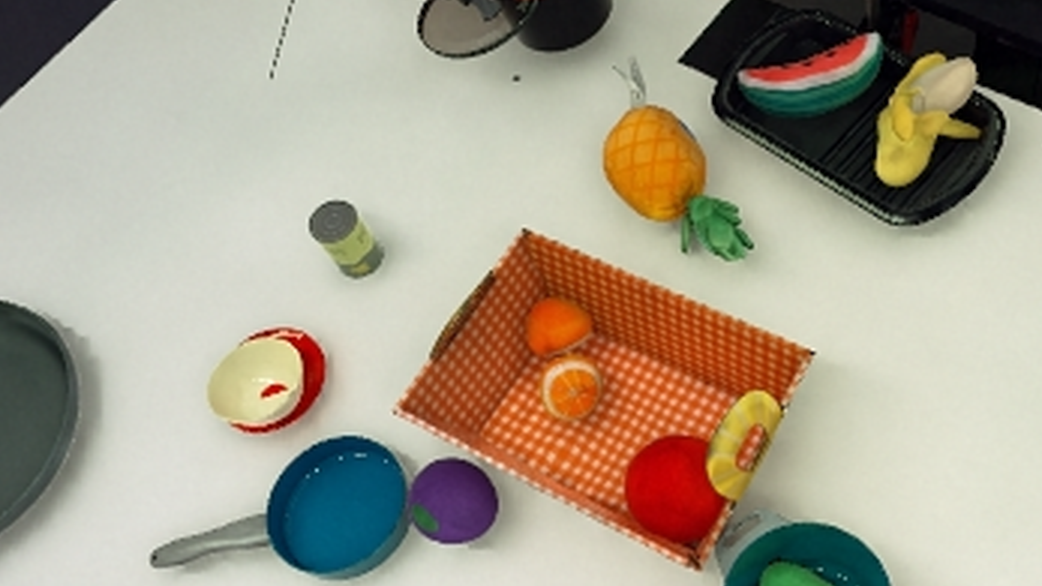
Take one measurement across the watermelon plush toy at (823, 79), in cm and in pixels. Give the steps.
Actual size: about 11.8 cm
Edges: (750, 102), (879, 63)
Apparent size = sqrt((879 - 750)^2 + (102 - 63)^2) = 135 px
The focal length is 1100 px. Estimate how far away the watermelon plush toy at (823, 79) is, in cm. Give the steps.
Distance from the camera = focal length * actual size / apparent size = 1100 * 11.8 / 135 = 96.1 cm
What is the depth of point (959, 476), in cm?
83.4
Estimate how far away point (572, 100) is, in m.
1.05
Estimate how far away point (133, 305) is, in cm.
101.1
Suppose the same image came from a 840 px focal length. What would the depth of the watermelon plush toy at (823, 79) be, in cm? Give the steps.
Distance from the camera = focal length * actual size / apparent size = 840 * 11.8 / 135 = 73.4 cm
